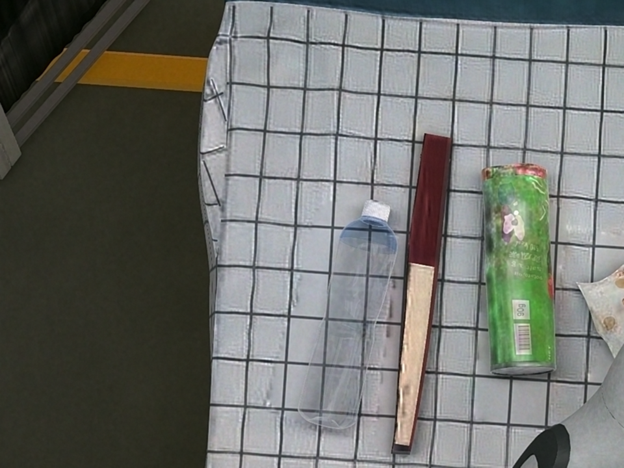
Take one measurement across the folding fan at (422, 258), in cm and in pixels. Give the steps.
Physical size ~ 33.2 cm
Endpoints: (402, 454), (436, 135)
Apparent size = sqrt((436 - 402)**2 + (454 - 135)**2) = 321 px
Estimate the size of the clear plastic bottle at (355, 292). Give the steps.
Physical size ~ 21.7 cm
Endpoints: (323, 426), (374, 217)
Apparent size = sqrt((374 - 323)**2 + (426 - 217)**2) = 215 px
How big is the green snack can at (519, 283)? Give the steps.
Physical size ~ 20.0 cm
Endpoints: (513, 163), (523, 360)
Apparent size = sqrt((523 - 513)**2 + (360 - 163)**2) = 197 px
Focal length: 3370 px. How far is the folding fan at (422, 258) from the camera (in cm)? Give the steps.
Depth = focal length * physical size / apparent size = 3370 * 33.2 / 321 = 348.5 cm
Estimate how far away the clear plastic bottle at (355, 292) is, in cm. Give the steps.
Depth = focal length * physical size / apparent size = 3370 * 21.7 / 215 = 340.1 cm
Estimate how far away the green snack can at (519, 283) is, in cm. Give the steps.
Depth = focal length * physical size / apparent size = 3370 * 20.0 / 197 = 342.1 cm
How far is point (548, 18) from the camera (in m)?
3.49
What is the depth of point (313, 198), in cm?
344.6
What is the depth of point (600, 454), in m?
2.98
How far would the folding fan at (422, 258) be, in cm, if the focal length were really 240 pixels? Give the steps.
Depth = focal length * physical size / apparent size = 240 * 33.2 / 321 = 24.8 cm
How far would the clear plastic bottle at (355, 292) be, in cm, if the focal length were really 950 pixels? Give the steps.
Depth = focal length * physical size / apparent size = 950 * 21.7 / 215 = 95.9 cm
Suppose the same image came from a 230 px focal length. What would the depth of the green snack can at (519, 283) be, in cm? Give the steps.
Depth = focal length * physical size / apparent size = 230 * 20.0 / 197 = 23.4 cm
